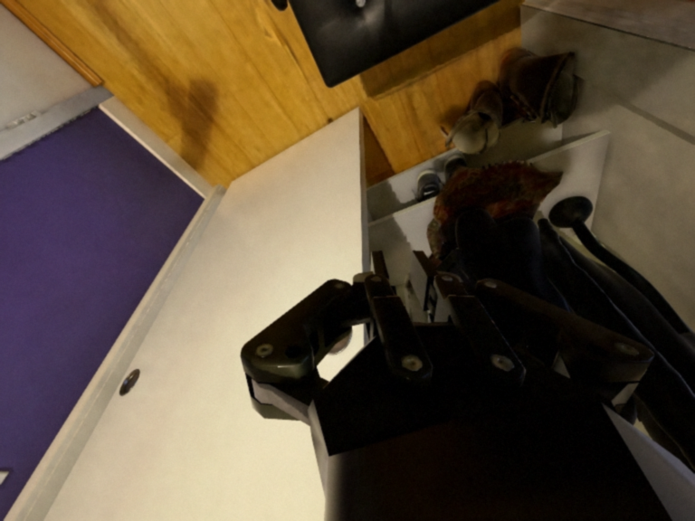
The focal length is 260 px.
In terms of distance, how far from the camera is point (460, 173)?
2.558ft

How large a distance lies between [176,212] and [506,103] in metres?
1.332

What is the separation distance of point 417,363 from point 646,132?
2.645 ft

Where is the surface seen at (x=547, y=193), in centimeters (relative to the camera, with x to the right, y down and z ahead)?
(55.1, -18.6, 71.1)

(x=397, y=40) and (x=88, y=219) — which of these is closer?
(x=397, y=40)

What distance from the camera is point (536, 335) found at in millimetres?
110

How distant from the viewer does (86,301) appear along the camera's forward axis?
2.427 feet

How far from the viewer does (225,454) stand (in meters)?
0.381

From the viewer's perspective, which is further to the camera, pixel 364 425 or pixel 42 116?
pixel 42 116

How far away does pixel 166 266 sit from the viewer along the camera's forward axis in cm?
94.0

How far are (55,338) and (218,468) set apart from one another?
0.645 m

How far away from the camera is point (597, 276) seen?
0.587 meters

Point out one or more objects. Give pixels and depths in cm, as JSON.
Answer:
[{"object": "boot", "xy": [528, 89], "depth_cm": 73.3}, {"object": "black stick", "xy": [582, 208], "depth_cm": 74.1}]

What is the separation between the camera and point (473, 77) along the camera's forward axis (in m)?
0.916

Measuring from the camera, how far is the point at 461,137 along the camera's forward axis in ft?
2.772

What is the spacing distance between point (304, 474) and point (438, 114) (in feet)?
3.808

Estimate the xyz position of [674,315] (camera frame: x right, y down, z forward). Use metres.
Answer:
(0.675, 0.113, 0.532)

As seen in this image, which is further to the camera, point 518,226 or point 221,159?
point 221,159
